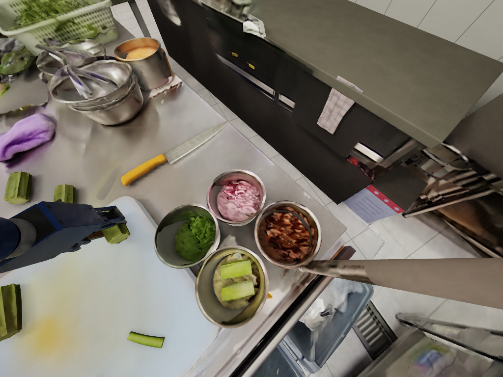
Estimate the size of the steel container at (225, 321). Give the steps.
Real size ≈ 13.1 cm
Opposite edges: (195, 286), (268, 286)
Apparent size = 268 - 195 = 73 px
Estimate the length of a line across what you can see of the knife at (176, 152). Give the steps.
Real size ≈ 31.8 cm
Opposite edges: (121, 182), (219, 130)
Apparent size = √((219 - 121)² + (182 - 130)²) = 111 px
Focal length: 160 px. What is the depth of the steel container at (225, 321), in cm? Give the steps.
Depth = focal length · real size / apparent size = 160 · 13.1 / 73 = 28.7 cm
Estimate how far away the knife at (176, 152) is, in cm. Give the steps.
Depth = focal length · real size / apparent size = 160 · 31.8 / 111 = 45.8 cm
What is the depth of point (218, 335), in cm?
32.9
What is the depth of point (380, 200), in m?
1.043
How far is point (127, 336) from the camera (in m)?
0.303
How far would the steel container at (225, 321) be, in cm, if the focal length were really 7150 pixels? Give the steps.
Depth = focal length · real size / apparent size = 7150 · 13.1 / 73 = 1283.1 cm
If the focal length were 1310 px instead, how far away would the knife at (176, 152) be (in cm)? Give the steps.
Depth = focal length · real size / apparent size = 1310 · 31.8 / 111 = 375.3 cm
